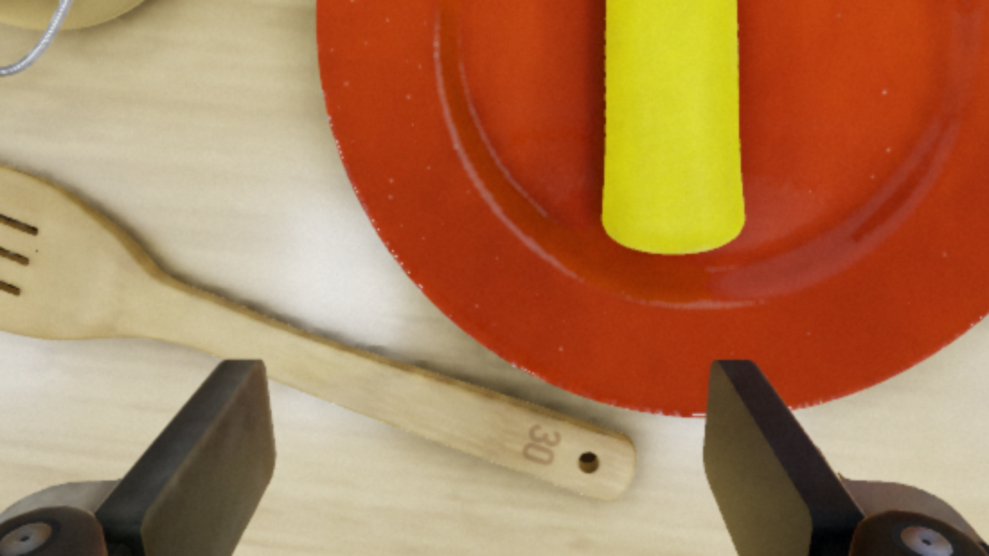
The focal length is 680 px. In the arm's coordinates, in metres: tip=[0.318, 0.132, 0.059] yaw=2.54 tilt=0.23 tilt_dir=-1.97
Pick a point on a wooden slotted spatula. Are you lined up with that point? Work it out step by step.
Wooden slotted spatula: at (69, 281)
Where the gripper would land: (514, 289)
Gap right in the image: about -0.164 m
Gap up in the image: about 0.000 m
Image right, in the arm's axes = (cos(yaw), sin(yaw)) = (cos(2.54), sin(2.54)) = (-0.824, 0.566)
Image up, in the arm's axes = (-sin(yaw), cos(yaw)) = (-0.566, -0.824)
Move = gap right * image right + gap up * image up = -0.164 * (-0.824, 0.566) + 0.000 * (-0.566, -0.824) = (0.135, -0.093) m
New position = tip + move = (0.318, 0.132) + (0.135, -0.093) = (0.453, 0.039) m
Length of the move = sqrt(0.135^2 + (-0.093)^2) = 0.164 m
Lined up (within 0.02 m)? 0.164 >= 0.02, so no
